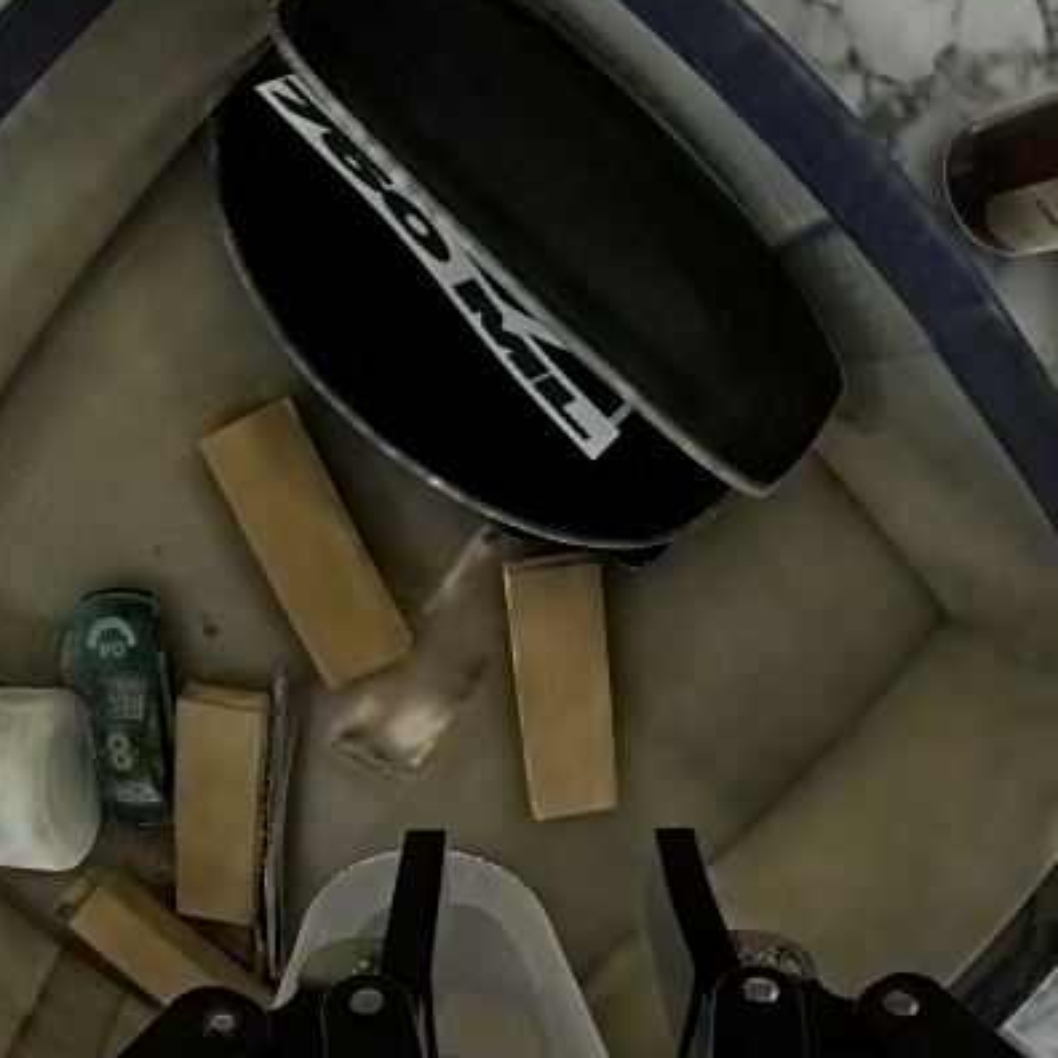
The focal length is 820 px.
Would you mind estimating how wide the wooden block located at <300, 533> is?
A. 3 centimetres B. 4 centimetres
A

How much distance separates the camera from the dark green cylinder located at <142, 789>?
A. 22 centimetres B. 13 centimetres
A

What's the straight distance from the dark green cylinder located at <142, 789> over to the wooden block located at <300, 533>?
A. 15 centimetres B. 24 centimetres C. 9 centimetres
C

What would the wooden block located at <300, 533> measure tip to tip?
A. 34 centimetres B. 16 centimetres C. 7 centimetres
C

